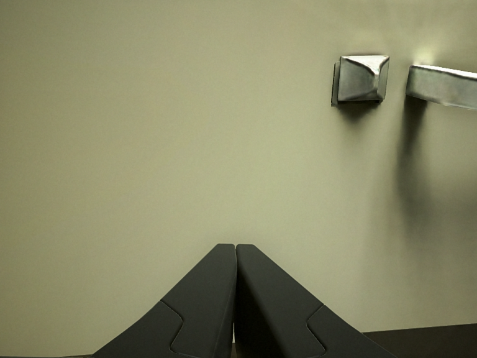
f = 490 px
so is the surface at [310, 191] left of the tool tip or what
No

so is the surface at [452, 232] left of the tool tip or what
No

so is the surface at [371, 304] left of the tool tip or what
No

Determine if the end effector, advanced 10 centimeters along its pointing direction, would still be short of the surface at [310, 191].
No

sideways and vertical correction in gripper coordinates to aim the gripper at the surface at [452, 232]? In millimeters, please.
78 millimeters to the right and 18 millimeters down

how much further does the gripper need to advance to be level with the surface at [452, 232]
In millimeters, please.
52 millimeters

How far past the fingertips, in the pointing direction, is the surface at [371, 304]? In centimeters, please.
4.6 centimeters

